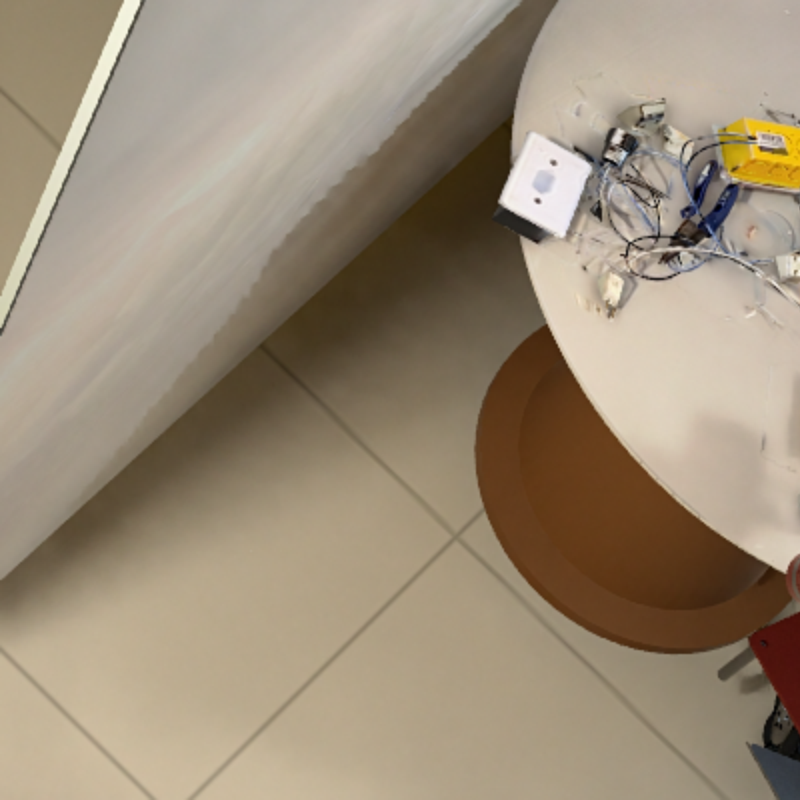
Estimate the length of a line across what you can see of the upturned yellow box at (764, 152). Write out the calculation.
Actual size: about 8.5 cm
Edges: (763, 185), (765, 120)
Size in the image = sqrt((765 - 763)^2 + (185 - 120)^2) = 65 px
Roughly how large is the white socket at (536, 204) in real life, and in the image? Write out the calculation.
Actual size: about 11.8 cm
Edges: (524, 236), (560, 148)
Size in the image = sqrt((560 - 524)^2 + (236 - 148)^2) = 95 px
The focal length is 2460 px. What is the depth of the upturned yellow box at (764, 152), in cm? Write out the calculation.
Distance from the camera = focal length * actual size / size in the image = 2460 * 8.5 / 65 = 321.7 cm
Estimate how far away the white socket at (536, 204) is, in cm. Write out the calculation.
Distance from the camera = focal length * actual size / size in the image = 2460 * 11.8 / 95 = 305.6 cm
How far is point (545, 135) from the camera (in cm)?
304.8
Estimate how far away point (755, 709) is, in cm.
373.1
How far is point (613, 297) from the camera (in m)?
2.958
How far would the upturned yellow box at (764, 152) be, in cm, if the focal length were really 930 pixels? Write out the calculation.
Distance from the camera = focal length * actual size / size in the image = 930 * 8.5 / 65 = 121.6 cm
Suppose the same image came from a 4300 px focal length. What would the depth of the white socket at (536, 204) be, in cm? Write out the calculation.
Distance from the camera = focal length * actual size / size in the image = 4300 * 11.8 / 95 = 534.1 cm
